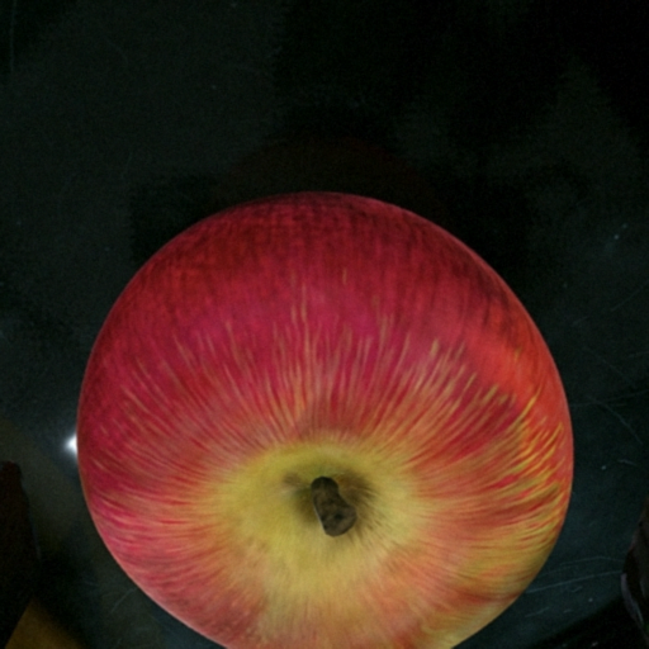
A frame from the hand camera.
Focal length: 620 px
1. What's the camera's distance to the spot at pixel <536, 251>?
Roughly 13.0 centimeters.
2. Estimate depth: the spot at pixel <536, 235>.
Roughly 12.9 centimeters.
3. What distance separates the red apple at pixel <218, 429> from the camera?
Roughly 7.1 centimeters.
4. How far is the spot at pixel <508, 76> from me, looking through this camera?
Roughly 11.6 centimeters.
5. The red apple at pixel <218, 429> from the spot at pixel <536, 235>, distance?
Roughly 8.6 centimeters.
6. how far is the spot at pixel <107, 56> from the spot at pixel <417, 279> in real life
Roughly 8.1 centimeters.
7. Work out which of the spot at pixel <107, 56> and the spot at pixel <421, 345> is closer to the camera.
The spot at pixel <421, 345>.
